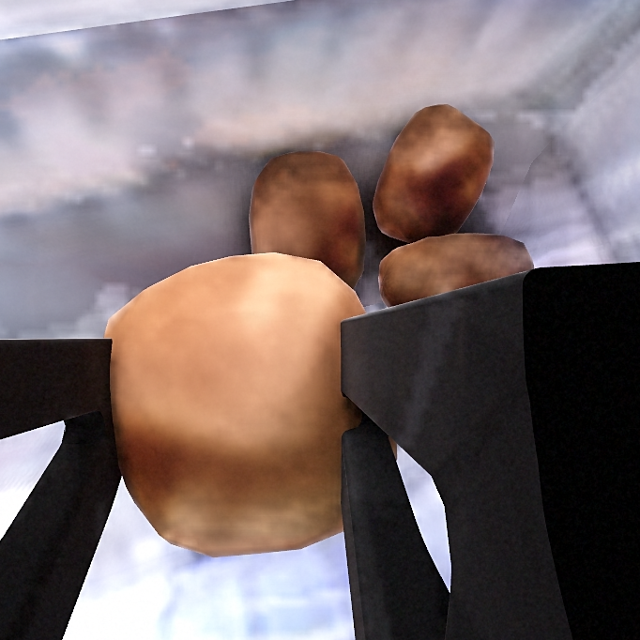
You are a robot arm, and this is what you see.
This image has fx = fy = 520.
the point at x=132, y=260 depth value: 125 mm.
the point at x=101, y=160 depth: 120 mm.
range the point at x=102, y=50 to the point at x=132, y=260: 48 mm.
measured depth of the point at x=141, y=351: 73 mm.
